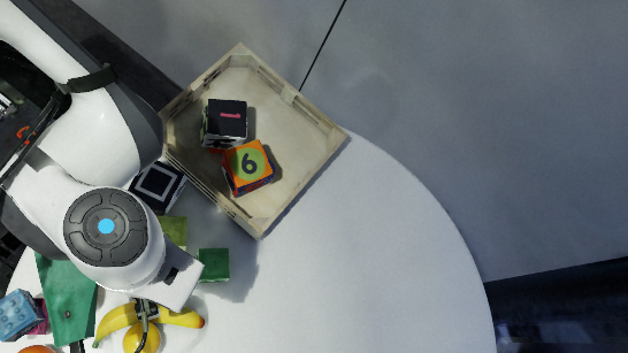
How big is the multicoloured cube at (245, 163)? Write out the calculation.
Real size ~ 9.1 cm
Edge pixels: (238, 146), (257, 189)
Size in the image = sqrt((257 - 238)**2 + (189 - 146)**2) = 47 px
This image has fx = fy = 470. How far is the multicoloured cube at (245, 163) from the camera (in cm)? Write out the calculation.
Depth = focal length * real size / size in the image = 470 * 9.1 / 47 = 91.0 cm
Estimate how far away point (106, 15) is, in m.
2.06
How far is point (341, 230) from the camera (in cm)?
94.1
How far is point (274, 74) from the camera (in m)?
0.96
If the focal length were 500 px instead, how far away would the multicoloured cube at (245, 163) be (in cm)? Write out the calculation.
Depth = focal length * real size / size in the image = 500 * 9.1 / 47 = 96.8 cm
